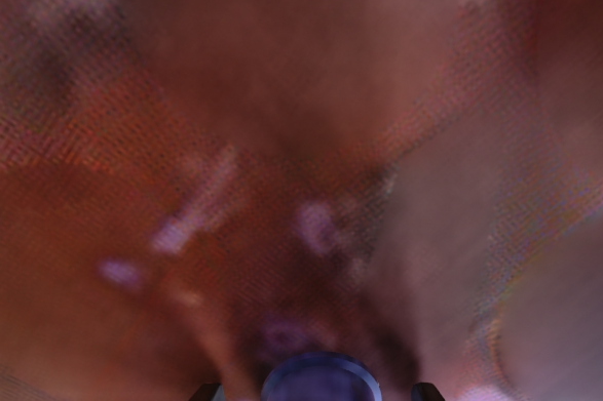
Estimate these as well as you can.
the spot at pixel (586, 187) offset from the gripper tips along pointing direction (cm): 1.0
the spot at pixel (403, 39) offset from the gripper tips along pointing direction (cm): 1.1
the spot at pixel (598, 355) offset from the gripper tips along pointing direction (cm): 0.6
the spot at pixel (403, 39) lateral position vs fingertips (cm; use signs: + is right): +1.7
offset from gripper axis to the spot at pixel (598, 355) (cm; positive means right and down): +7.6, -0.8
